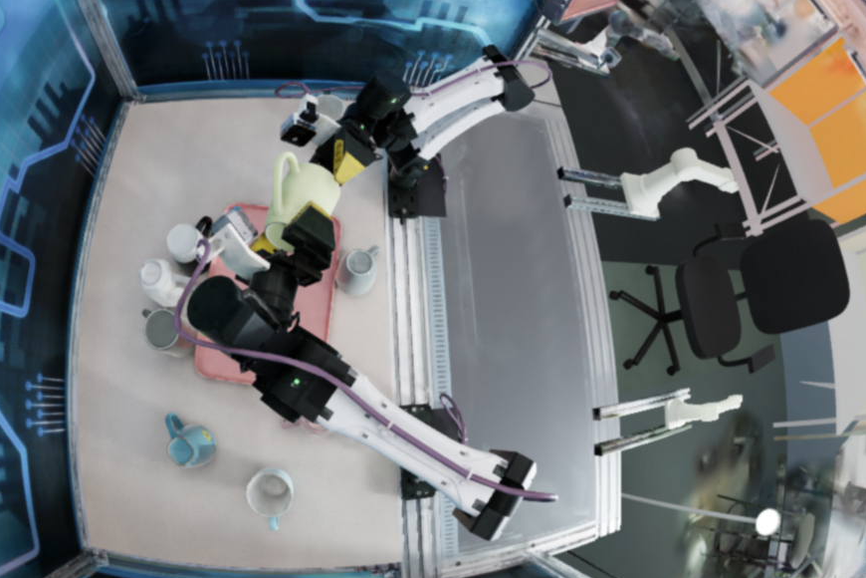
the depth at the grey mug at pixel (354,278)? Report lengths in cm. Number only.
74

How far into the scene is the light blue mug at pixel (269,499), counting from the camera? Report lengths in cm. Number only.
65

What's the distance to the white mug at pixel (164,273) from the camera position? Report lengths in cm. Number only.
64

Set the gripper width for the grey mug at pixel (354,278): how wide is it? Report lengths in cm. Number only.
7

